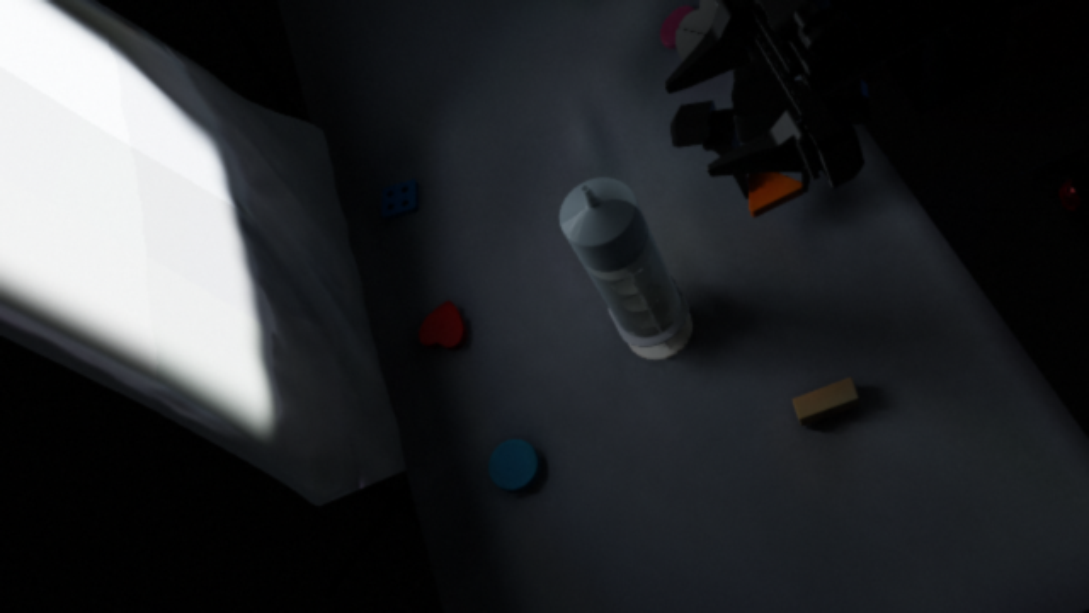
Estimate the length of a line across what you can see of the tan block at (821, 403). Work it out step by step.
Real size ≈ 5.7 cm
Edges: (796, 412), (855, 391)
Size in the image = √((855 − 796)² + (412 − 391)²) = 63 px
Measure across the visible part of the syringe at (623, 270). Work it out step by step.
Real size ≈ 6.5 cm
Edges: (595, 285), (659, 252)
Size in the image = √((659 − 595)² + (285 − 252)²) = 72 px
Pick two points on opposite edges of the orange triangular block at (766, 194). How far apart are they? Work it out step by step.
Real size ≈ 5.3 cm
Edges: (748, 194), (801, 194)
Size in the image = 801 − 748 = 53 px
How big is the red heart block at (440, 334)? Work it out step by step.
Real size ≈ 5.4 cm
Edges: (425, 347), (462, 316)
Size in the image = √((462 − 425)² + (347 − 316)²) = 48 px
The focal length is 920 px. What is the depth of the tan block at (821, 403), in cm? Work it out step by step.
Distance from the camera = focal length × real size ÷ size in the image = 920 × 5.7 ÷ 63 = 83.2 cm
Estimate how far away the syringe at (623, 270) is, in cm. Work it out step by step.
Distance from the camera = focal length × real size ÷ size in the image = 920 × 6.5 ÷ 72 = 83.1 cm
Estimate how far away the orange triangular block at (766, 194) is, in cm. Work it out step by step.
Distance from the camera = focal length × real size ÷ size in the image = 920 × 5.3 ÷ 53 = 92.0 cm
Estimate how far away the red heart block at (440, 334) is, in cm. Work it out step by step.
Distance from the camera = focal length × real size ÷ size in the image = 920 × 5.4 ÷ 48 = 103.5 cm
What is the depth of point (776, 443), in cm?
88.9
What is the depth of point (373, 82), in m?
1.28
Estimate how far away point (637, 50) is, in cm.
115.2
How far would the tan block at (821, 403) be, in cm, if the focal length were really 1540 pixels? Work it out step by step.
Distance from the camera = focal length × real size ÷ size in the image = 1540 × 5.7 ÷ 63 = 139.3 cm
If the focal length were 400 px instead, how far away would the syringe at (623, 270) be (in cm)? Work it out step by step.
Distance from the camera = focal length × real size ÷ size in the image = 400 × 6.5 ÷ 72 = 36.1 cm
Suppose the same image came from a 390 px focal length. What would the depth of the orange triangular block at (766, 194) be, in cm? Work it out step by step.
Distance from the camera = focal length × real size ÷ size in the image = 390 × 5.3 ÷ 53 = 39.0 cm
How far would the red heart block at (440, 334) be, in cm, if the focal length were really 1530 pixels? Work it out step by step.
Distance from the camera = focal length × real size ÷ size in the image = 1530 × 5.4 ÷ 48 = 172.1 cm
